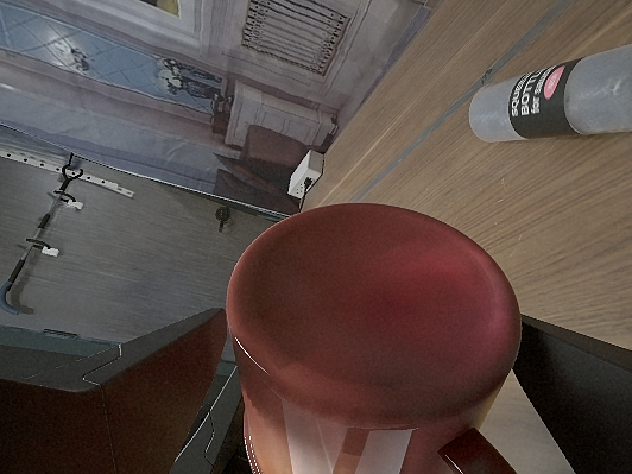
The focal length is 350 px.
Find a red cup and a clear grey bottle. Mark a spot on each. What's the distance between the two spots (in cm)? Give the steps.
Red cup: pixel (408, 295), depth ≈ 9.4 cm
Clear grey bottle: pixel (618, 84), depth ≈ 24.2 cm
Difference in the image plane ≈ 21.8 cm
Depth difference = 24.2 - 9.4 = 14.8 cm
Straight-line distance = sqrt(difference in the image plane^2 + depth difference^2) = sqrt(21.8^2 + 14.8^2) = 26.3 cm
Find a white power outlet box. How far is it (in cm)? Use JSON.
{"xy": [301, 189], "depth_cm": 102.0}
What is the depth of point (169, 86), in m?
0.816
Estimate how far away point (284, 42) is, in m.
0.710
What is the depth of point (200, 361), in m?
0.090
